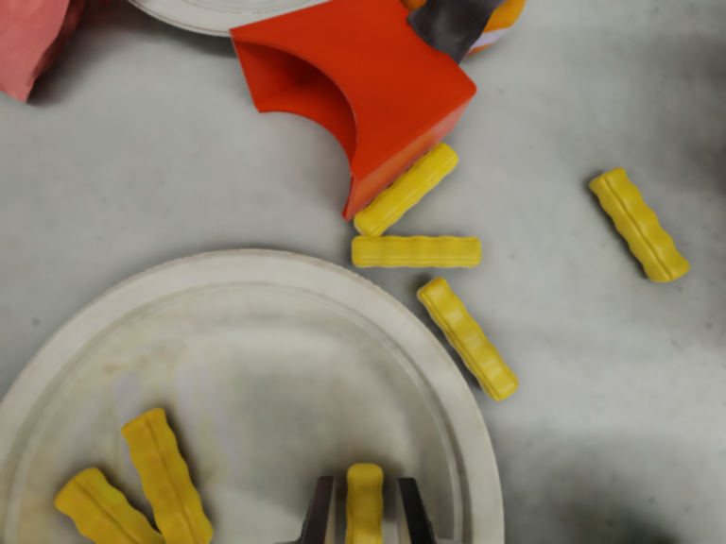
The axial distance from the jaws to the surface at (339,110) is 0.6 cm.
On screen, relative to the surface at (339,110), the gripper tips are lower.
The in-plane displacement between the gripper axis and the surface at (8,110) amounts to 16.8 cm left and 16.5 cm up.
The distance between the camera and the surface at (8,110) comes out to 13.1 cm.
